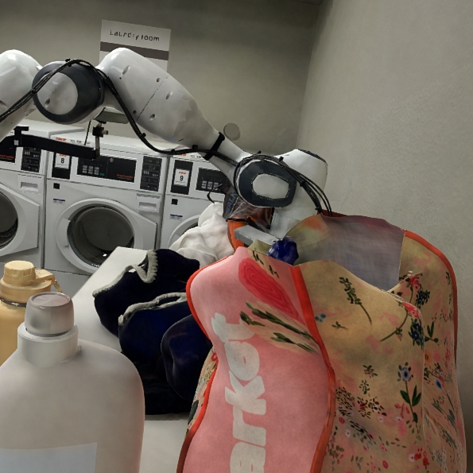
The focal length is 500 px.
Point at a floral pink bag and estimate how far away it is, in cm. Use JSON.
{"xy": [325, 443], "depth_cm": 47.9}
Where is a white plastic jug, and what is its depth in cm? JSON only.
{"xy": [84, 421], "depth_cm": 50.2}
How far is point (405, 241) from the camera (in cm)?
66.1
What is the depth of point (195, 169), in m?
2.913
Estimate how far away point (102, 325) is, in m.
1.130
